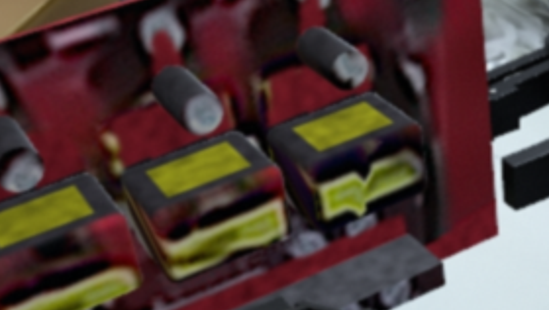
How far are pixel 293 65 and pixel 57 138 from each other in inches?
2.78

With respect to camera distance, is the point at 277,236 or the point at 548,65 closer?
the point at 277,236

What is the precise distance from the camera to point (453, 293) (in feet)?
1.898

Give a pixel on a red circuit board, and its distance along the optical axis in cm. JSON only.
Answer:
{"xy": [220, 181], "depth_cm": 30.4}

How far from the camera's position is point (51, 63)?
29.8cm

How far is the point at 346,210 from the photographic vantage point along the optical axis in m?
0.321

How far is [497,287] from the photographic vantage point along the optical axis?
584 mm

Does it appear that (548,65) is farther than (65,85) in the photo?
Yes

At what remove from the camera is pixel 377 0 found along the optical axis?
1.094 feet

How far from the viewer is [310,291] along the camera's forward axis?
0.356 metres

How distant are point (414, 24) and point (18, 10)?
35.7 centimetres

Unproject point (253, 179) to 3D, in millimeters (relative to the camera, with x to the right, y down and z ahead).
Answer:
(-5, 7, 304)

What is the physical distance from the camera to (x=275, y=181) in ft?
1.004

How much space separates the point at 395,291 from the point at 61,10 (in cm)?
30.8

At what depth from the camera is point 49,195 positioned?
1.000 ft

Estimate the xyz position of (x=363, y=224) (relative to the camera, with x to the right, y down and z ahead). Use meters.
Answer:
(0.029, 0.023, 0.365)

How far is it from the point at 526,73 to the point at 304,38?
12.5cm
